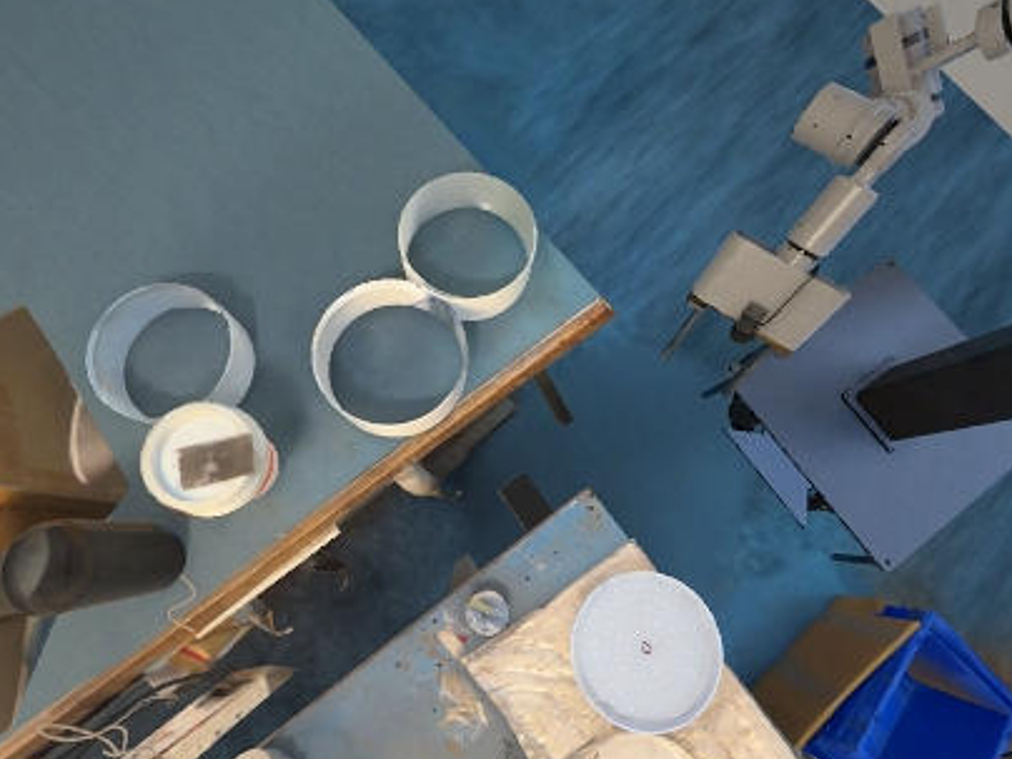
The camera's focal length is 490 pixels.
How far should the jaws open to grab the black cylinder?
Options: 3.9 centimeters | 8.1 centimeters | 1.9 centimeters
8.1 centimeters

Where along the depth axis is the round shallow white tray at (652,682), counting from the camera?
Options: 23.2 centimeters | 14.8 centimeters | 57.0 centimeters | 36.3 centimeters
57.0 centimeters

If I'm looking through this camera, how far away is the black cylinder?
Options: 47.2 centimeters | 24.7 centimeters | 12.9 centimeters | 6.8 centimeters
47.2 centimeters

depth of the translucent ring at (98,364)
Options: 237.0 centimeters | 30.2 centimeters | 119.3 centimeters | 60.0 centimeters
60.0 centimeters

